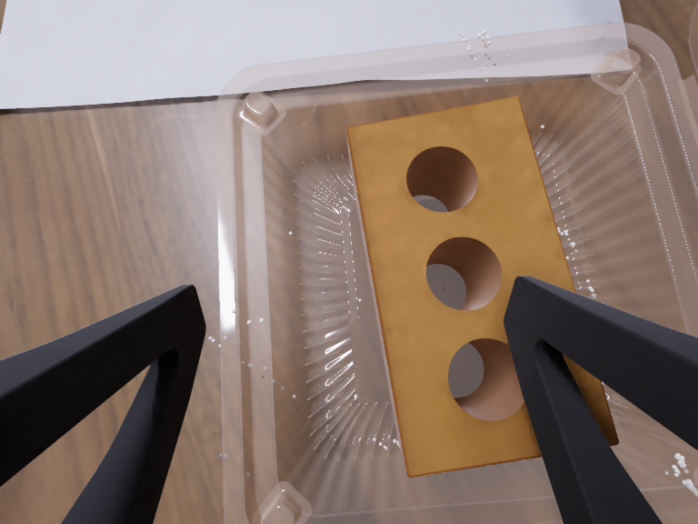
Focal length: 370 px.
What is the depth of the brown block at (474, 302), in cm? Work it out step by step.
True size ≈ 9.8 cm
Opposite edges: (441, 110), (503, 462)
Size in the image = √((503 - 441)² + (462 - 110)²) = 357 px
Distance from the camera = focal length · true size / size in the image = 370 · 9.8 / 357 = 10.2 cm
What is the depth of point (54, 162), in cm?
16.3
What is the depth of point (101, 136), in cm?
16.4
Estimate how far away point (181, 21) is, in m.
0.172
